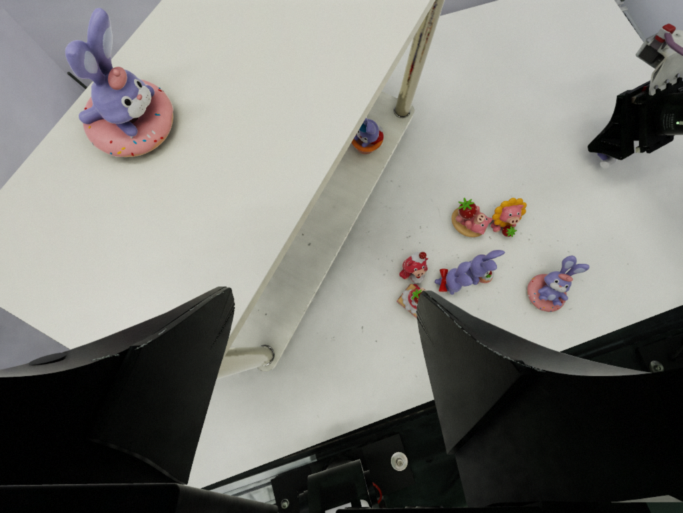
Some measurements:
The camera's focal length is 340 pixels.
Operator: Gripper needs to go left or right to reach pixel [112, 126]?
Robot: left
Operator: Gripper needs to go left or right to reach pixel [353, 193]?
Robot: right
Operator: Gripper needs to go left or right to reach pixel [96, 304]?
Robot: left
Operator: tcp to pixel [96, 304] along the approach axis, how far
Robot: 4 cm
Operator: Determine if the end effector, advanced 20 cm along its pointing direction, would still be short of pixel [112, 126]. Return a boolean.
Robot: false
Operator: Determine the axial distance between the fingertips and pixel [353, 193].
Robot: 35 cm
